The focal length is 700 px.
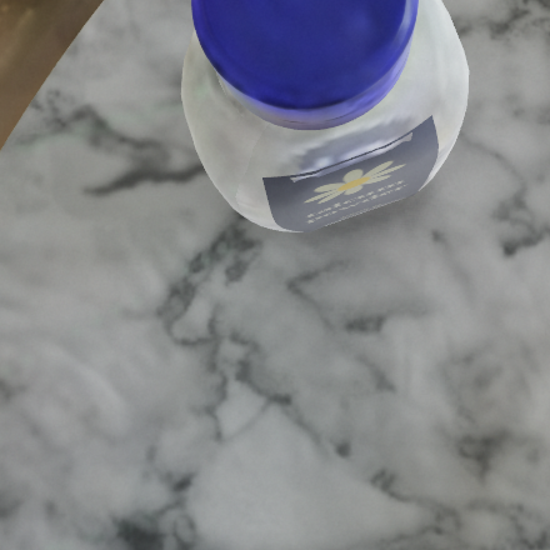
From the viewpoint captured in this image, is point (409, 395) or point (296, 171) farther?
point (409, 395)

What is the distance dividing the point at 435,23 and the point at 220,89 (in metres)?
0.047

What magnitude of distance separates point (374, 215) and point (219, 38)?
139 millimetres

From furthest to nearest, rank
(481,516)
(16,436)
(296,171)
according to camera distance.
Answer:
(16,436), (481,516), (296,171)

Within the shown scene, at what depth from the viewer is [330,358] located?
24.5 centimetres

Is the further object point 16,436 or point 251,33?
point 16,436

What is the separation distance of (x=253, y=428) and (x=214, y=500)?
0.088ft

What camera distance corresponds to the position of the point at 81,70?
10.42 inches

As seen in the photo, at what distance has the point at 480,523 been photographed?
0.772 feet

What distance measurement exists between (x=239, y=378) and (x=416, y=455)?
2.59 inches

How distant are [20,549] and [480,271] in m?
0.183

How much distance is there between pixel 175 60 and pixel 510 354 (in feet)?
0.528

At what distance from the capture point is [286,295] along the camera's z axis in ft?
0.816

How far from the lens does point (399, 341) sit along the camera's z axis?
24.2 cm

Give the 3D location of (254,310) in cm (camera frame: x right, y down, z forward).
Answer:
(-0.7, 1.2, 25.0)

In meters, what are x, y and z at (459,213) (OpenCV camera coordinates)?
(0.065, -0.022, 0.241)

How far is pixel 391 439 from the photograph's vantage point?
24.1cm

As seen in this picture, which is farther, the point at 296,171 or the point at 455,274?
the point at 455,274

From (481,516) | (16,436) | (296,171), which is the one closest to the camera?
(296,171)

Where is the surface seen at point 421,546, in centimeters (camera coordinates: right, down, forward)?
(4.9, 8.9, 23.8)

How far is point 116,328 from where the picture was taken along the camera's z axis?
25.7 cm

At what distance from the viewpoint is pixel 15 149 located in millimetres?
266

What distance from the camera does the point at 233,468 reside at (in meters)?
0.248
